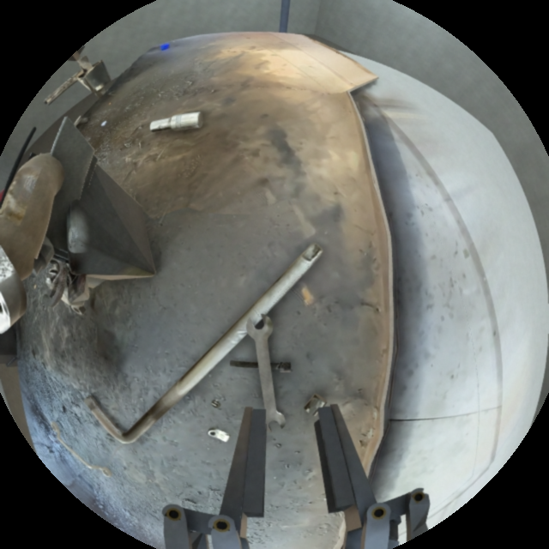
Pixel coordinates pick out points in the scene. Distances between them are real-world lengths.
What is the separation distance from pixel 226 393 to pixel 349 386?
0.369 feet

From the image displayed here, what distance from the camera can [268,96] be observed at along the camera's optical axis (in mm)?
238

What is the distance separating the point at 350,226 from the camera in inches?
7.66

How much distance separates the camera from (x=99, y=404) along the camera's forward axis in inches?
5.48

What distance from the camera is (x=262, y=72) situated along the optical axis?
26.0 centimetres

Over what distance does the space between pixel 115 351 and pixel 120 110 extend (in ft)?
1.436

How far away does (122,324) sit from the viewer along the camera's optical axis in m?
0.162

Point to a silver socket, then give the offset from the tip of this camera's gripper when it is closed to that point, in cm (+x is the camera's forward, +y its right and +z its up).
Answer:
(193,119), offset (9.6, -11.4, 28.3)

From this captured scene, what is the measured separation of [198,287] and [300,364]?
0.369 ft

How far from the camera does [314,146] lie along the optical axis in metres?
0.216

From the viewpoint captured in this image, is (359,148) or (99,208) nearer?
(99,208)

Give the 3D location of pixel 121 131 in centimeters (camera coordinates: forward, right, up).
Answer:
(21.6, -25.6, 23.9)

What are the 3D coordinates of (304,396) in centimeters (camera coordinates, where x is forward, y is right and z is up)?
(15.9, 2.7, -10.9)

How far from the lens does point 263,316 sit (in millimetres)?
157

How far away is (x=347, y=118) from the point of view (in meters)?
0.227

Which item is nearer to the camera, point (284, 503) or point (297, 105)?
point (284, 503)

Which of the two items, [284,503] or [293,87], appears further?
[293,87]

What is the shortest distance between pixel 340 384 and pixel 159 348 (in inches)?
6.67

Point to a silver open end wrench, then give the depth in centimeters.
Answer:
[258,334], 15.5 centimeters
